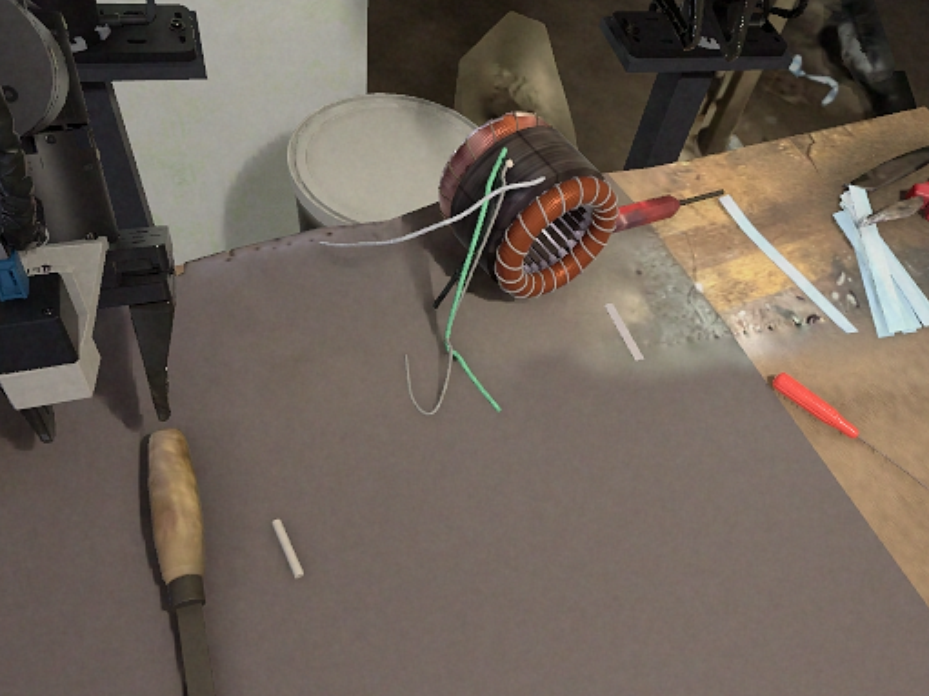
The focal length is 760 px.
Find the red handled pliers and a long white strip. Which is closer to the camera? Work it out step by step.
Red handled pliers: at (915, 193), depth ≈ 74.9 cm
Long white strip: at (824, 300), depth ≈ 65.9 cm
Compare the depths: 65.9 < 74.9
Answer: long white strip
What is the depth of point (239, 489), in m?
0.458
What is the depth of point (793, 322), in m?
0.638
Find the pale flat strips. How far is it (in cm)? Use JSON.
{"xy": [909, 288], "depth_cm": 68.7}
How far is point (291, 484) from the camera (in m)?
0.467
